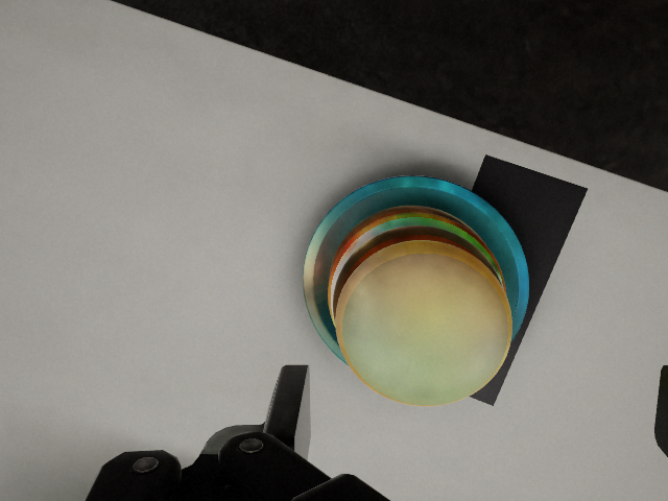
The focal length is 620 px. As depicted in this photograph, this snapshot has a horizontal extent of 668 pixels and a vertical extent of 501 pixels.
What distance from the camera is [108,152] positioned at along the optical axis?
27.6 centimetres

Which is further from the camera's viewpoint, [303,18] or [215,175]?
[303,18]

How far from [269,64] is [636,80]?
0.919 m

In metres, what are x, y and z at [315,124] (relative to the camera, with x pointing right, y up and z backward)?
(-0.008, 0.054, -0.268)

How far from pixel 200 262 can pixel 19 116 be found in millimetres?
102

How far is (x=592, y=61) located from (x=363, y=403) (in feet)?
2.917

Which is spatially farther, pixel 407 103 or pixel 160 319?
pixel 160 319

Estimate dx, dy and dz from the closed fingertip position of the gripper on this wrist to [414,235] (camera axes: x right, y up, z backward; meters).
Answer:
(-0.009, 0.041, -0.058)

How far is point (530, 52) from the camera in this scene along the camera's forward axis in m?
0.999

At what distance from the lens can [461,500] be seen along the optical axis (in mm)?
307

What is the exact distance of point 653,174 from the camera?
1034 millimetres

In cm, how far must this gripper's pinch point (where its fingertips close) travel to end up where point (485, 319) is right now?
4.7

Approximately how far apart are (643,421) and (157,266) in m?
0.238

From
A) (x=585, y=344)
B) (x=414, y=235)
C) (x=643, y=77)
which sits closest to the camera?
(x=414, y=235)

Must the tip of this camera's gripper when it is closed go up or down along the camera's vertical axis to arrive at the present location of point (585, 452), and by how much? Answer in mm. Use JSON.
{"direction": "down", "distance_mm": 62}

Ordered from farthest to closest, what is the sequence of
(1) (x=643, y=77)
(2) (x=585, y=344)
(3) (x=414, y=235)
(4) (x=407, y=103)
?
(1) (x=643, y=77), (2) (x=585, y=344), (4) (x=407, y=103), (3) (x=414, y=235)

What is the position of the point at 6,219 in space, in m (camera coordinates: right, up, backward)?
(-0.150, 0.014, -0.286)

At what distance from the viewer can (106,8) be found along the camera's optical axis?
0.262 meters

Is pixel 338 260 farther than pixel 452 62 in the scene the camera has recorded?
No

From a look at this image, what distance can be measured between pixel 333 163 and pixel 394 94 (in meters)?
0.792

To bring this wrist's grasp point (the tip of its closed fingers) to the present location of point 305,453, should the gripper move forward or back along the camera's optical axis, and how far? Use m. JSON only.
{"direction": "back", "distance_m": 0.025}

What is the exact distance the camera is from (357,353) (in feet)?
0.717

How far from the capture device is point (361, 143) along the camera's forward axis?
0.269 meters

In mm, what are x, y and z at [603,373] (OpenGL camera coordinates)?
(125, -57, -288)

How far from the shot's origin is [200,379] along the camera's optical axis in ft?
0.983

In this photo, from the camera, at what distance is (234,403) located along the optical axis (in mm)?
302

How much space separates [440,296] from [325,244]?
7.0cm
